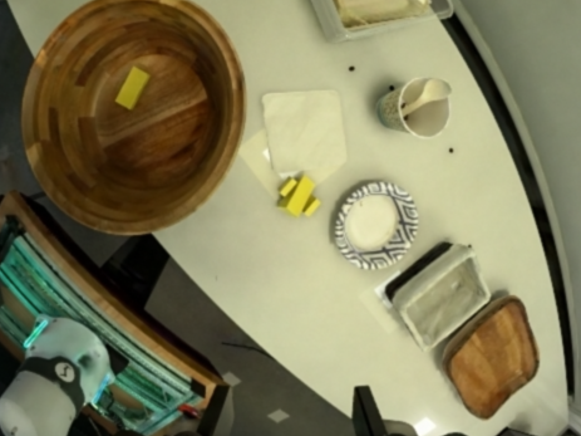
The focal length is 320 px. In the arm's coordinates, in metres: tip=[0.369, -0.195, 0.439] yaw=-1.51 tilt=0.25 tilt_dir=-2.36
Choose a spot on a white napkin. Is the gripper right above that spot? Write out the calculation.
White napkin: at (294, 138)
Spot straight below the gripper: (256, 209)
Error right in the image ≈ 0.063 m
Error up in the image ≈ 0.113 m
Image right, in the arm's axes = (cos(yaw), sin(yaw)) = (cos(-1.51), sin(-1.51)) = (0.061, -0.998)
Image up, in the arm's axes = (-sin(yaw), cos(yaw)) = (0.998, 0.061)
Move = error right · image right + error up · image up = 0.063 · (0.061, -0.998) + 0.113 · (0.998, 0.061) = (0.117, -0.056) m
Target = tip + move = (0.369, -0.195) + (0.117, -0.056) = (0.486, -0.251) m
Length of the move = √(0.117² + (-0.056)²) = 0.130 m
Lined up (within 0.02 m)? 0.130 ≥ 0.02, so no
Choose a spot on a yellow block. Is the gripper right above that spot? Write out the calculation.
Yellow block: at (129, 99)
Spot straight below the gripper: (256, 209)
Error right in the image ≈ -0.193 m
Error up in the image ≈ 0.179 m
Image right, in the arm's axes = (cos(yaw), sin(yaw)) = (cos(-1.51), sin(-1.51)) = (0.061, -0.998)
Image up, in the arm's axes = (-sin(yaw), cos(yaw)) = (0.998, 0.061)
Move = error right · image right + error up · image up = -0.193 · (0.061, -0.998) + 0.179 · (0.998, 0.061) = (0.167, 0.204) m
Target = tip + move = (0.369, -0.195) + (0.167, 0.204) = (0.536, 0.009) m
Length of the move = √(0.167² + 0.204²) = 0.264 m
Lined up (within 0.02 m)? 0.264 ≥ 0.02, so no
